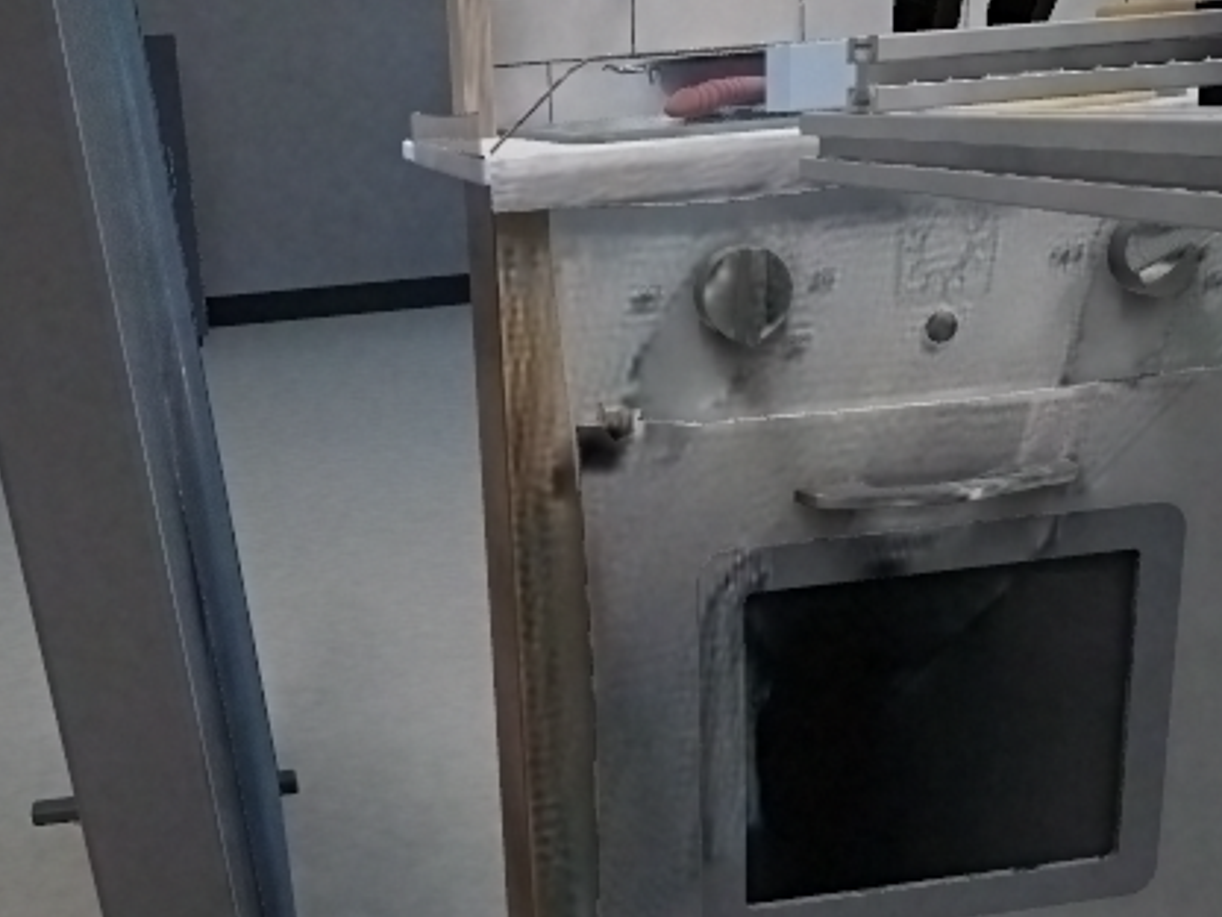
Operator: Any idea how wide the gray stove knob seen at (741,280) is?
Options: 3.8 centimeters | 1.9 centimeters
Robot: 3.8 centimeters
